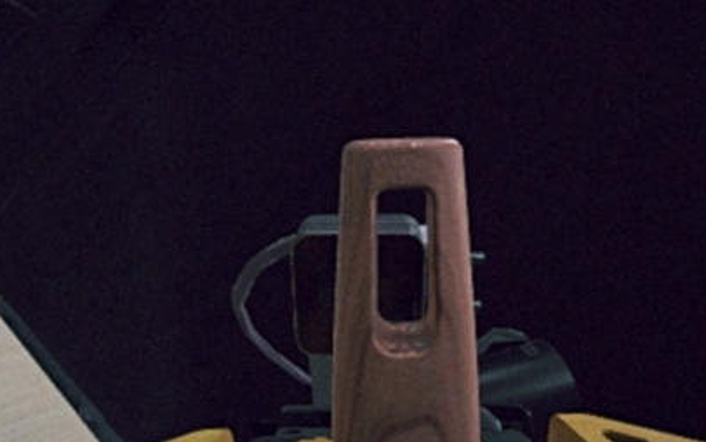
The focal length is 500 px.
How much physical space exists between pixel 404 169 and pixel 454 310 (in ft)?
0.066

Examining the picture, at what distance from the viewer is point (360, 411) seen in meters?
0.068

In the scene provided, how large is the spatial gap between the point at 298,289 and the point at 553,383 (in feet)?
0.483

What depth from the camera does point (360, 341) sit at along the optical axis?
2.63 inches

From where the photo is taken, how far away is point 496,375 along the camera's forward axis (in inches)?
9.27

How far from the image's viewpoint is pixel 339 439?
0.231ft

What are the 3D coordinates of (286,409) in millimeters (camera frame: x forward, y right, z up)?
(159, -22, -63)

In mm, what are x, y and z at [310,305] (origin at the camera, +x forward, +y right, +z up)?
(152, -13, -27)

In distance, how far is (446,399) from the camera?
0.066 m

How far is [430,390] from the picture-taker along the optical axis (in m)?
0.066

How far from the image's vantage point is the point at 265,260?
0.247 meters

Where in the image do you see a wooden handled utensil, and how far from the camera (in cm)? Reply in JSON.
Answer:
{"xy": [376, 380], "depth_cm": 6.6}

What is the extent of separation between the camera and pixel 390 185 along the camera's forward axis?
0.065 m
